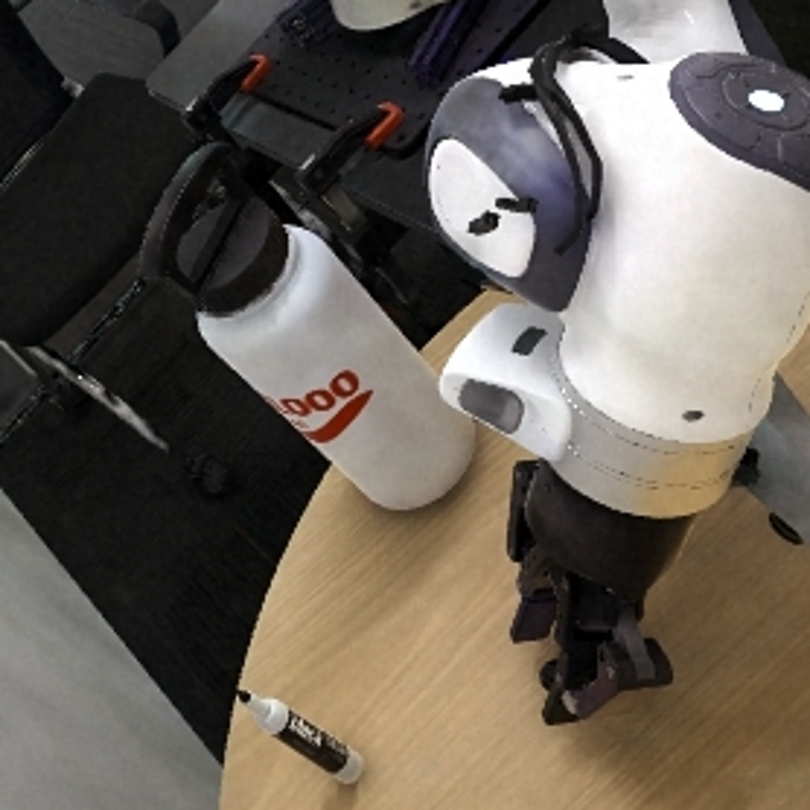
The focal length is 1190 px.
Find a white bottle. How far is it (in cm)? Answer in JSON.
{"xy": [409, 435], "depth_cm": 74.2}
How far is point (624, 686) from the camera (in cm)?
53.6
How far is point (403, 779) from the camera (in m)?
0.682
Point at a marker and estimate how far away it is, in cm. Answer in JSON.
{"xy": [348, 767], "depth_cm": 68.9}
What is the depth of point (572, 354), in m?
0.498
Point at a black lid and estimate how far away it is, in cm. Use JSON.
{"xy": [246, 237], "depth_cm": 66.1}
